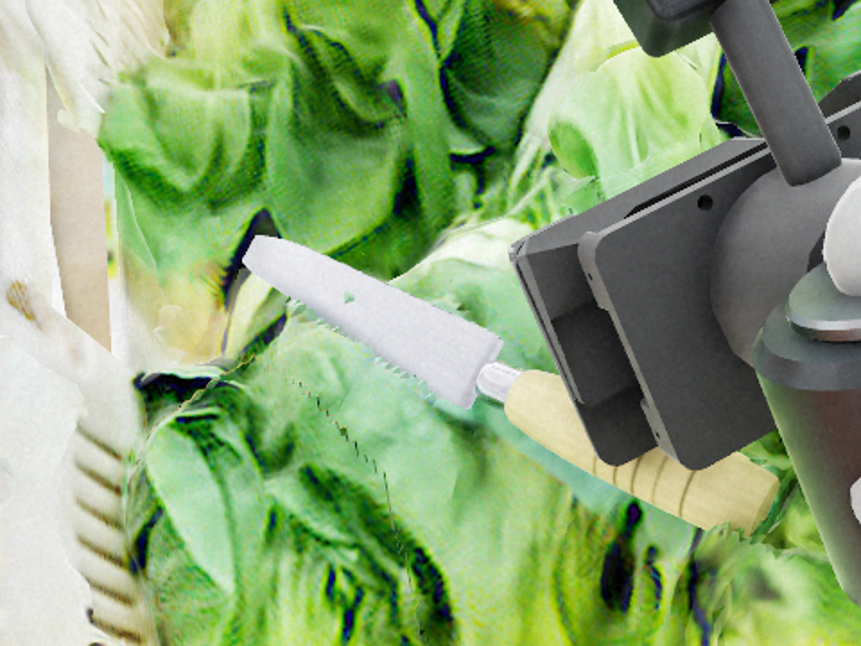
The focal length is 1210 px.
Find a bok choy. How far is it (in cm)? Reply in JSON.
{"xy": [264, 523], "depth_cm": 35.6}
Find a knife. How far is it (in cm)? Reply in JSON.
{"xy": [657, 481], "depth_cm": 33.9}
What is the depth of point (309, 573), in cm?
35.6
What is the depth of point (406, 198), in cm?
47.2
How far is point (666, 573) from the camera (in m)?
0.354
